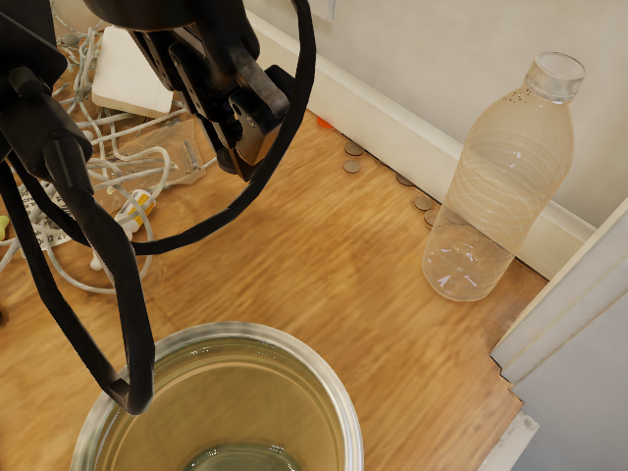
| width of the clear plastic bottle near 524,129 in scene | 6 cm |
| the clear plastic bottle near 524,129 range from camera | 25 cm |
